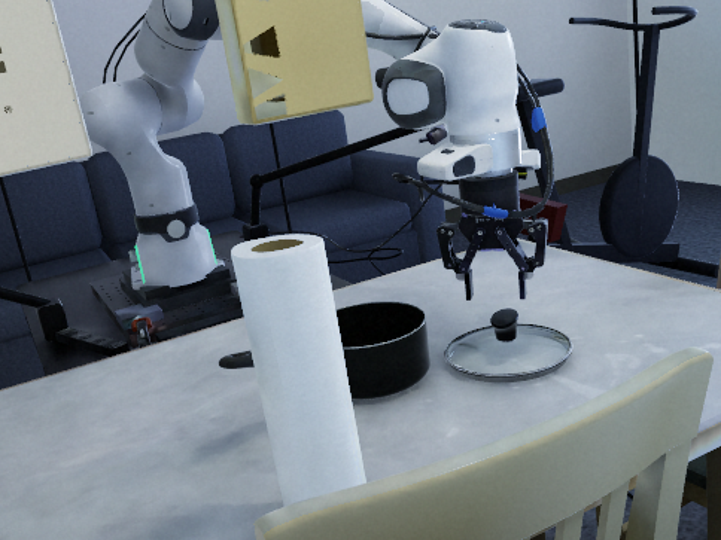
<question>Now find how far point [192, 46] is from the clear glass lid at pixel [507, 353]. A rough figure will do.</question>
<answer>The distance of the clear glass lid at pixel [507, 353] from point [192, 46] is about 73 centimetres.</answer>
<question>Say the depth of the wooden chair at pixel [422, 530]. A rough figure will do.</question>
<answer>The wooden chair at pixel [422, 530] appears at a camera distance of 57 centimetres.</answer>
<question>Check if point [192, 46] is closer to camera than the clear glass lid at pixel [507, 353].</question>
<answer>No</answer>
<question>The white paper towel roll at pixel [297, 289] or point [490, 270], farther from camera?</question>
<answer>Of the white paper towel roll at pixel [297, 289] and point [490, 270], the one sitting further away is point [490, 270].</answer>
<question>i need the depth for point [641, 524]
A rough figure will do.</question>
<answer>Looking through the camera, point [641, 524] is about 78 centimetres away.</answer>
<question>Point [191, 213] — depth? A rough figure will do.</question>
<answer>The camera sees point [191, 213] at a depth of 148 centimetres.</answer>
